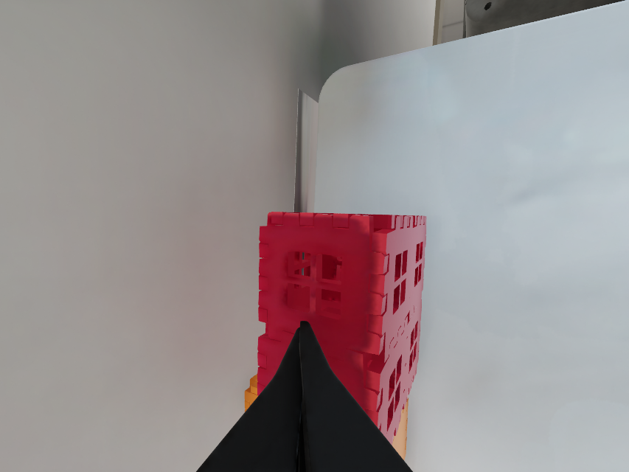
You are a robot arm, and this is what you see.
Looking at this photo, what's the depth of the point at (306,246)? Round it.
Approximately 11 cm.
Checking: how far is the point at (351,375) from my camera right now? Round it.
Somewhere near 10 cm.
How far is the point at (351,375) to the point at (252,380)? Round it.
Approximately 12 cm.
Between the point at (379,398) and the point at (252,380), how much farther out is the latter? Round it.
Just about 10 cm.
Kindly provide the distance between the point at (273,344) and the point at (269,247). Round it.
Best guess: 4 cm.
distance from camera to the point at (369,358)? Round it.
I'd say 10 cm.
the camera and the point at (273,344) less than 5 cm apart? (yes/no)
No
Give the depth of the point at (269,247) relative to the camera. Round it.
Somewhere near 11 cm.
